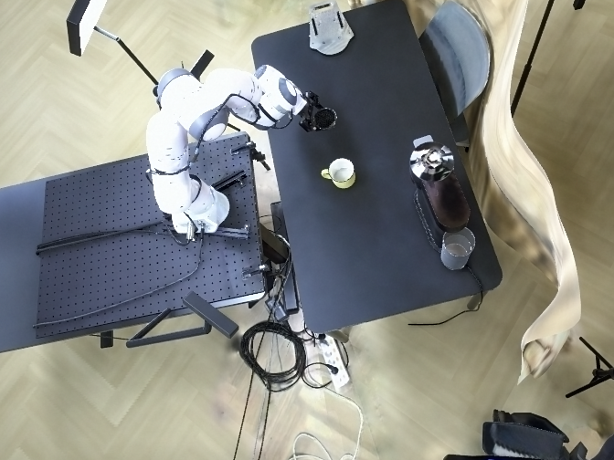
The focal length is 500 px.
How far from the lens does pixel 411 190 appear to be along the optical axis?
180.0cm

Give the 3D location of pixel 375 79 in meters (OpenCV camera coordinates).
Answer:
(0.278, -0.613, 1.960)

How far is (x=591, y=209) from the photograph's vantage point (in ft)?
7.695

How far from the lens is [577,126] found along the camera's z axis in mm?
2469

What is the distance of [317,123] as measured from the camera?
187.4 cm

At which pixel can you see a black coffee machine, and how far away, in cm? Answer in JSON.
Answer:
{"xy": [434, 158], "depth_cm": 148.5}

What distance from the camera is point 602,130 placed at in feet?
7.996

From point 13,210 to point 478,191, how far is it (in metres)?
2.114

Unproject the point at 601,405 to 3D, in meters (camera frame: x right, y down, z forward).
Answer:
(1.269, 0.753, 2.125)

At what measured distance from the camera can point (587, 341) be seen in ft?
7.218

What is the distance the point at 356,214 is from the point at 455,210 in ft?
1.479

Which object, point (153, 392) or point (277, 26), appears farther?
point (277, 26)

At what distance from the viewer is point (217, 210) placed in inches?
71.74

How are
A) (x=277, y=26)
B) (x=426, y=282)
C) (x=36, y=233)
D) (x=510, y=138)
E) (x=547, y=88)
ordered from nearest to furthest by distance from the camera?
(x=510, y=138) → (x=426, y=282) → (x=36, y=233) → (x=547, y=88) → (x=277, y=26)

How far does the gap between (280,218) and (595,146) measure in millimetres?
1673

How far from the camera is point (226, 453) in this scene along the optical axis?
240.8 cm

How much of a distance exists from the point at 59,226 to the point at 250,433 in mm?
1249

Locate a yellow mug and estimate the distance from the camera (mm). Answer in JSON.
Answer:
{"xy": [342, 175], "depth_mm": 1860}

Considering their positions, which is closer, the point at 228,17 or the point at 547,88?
the point at 547,88
